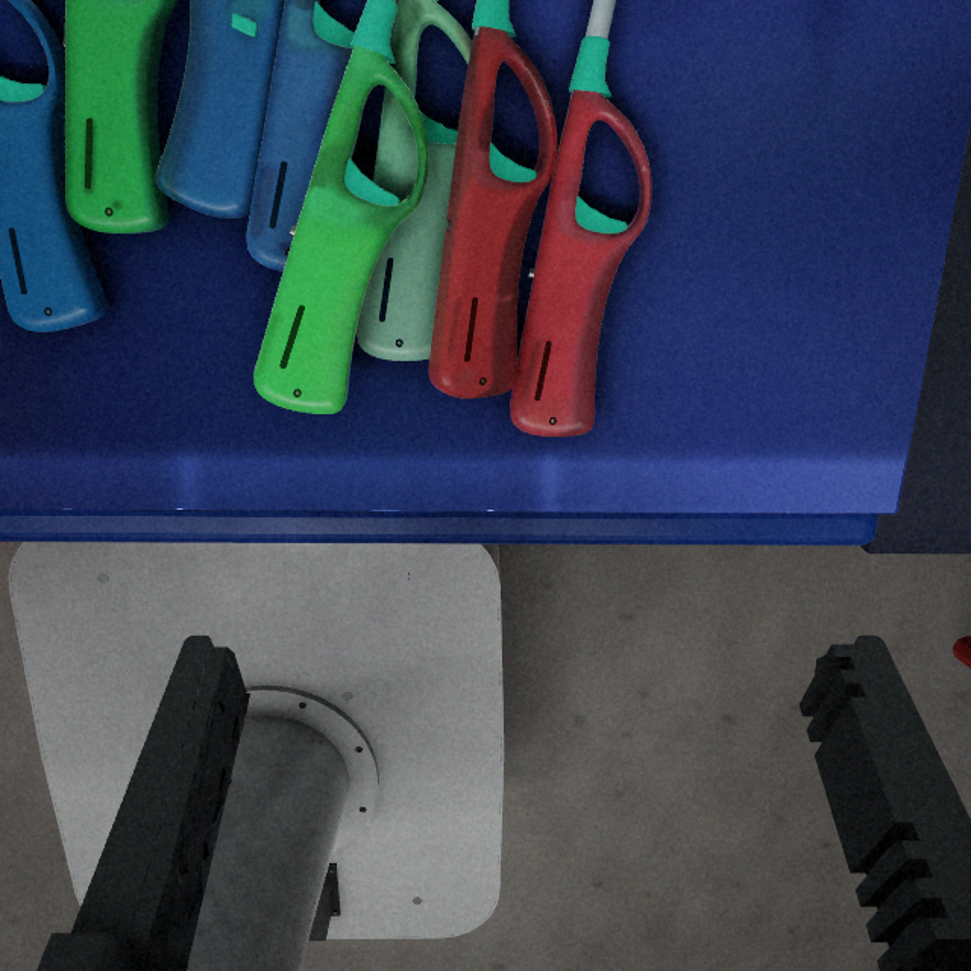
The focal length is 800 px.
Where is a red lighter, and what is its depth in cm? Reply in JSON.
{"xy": [556, 351], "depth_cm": 34.7}
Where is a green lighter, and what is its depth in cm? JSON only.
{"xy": [328, 301], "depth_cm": 32.2}
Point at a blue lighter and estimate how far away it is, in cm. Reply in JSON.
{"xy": [216, 76], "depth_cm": 31.2}
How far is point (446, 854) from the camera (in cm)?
101.0
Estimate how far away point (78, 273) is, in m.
0.336
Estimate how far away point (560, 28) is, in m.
0.322
